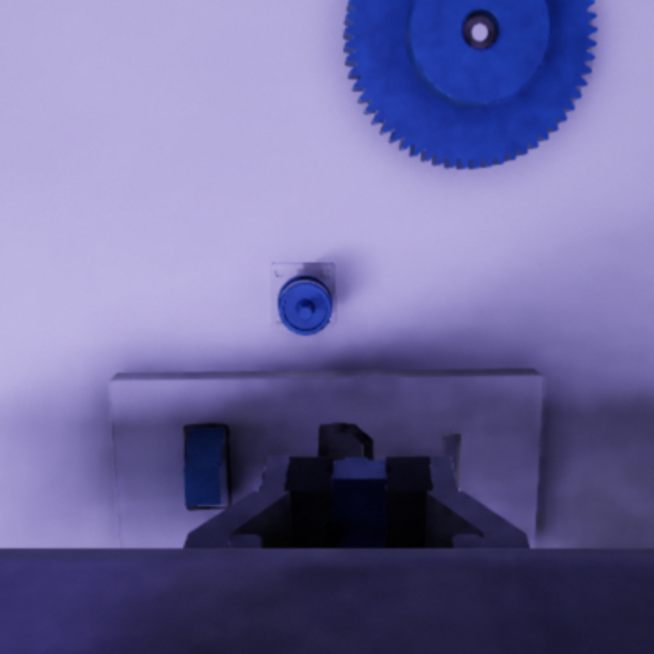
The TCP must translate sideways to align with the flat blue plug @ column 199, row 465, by 4.0 centimeters left.
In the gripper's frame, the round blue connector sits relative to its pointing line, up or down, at 3.4 centimeters up.
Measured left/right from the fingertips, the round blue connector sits 1.2 centimeters left.
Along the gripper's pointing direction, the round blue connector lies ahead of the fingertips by 1.8 centimeters.
